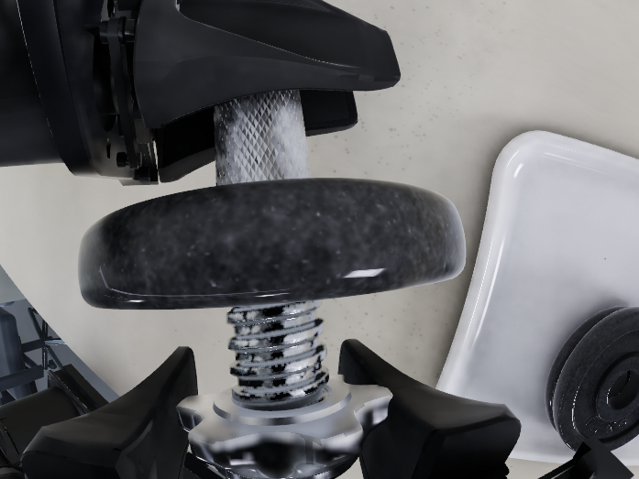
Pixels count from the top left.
<question>Tell me the distance from the camera to the black plate @ <123, 266>.</question>
<answer>4.1 cm</answer>
<question>Checking: how far is the black plate @ <123, 266> from the surface at <597, 187>?</question>
<answer>23.0 cm</answer>
<question>Tell me the distance from the camera to the silver star nut @ <334, 427>.</question>
<answer>6.0 cm</answer>
<question>What is the distance between the silver star nut @ <334, 427> and the surface at <459, 378>, measured point to point?</question>
<answer>16.1 cm</answer>
<question>Which one is closer up, the surface at <459, 378> or the surface at <96, 77>?</question>
<answer>the surface at <96, 77></answer>
<question>The surface at <437, 11> and the surface at <16, 332>: distance?</question>
<answer>181.5 cm</answer>
<question>camera to the surface at <437, 11> distance pls</question>
<answer>17.8 cm</answer>
<question>So how far is the surface at <383, 472> from the surface at <11, 79>?</question>
<answer>13.0 cm</answer>
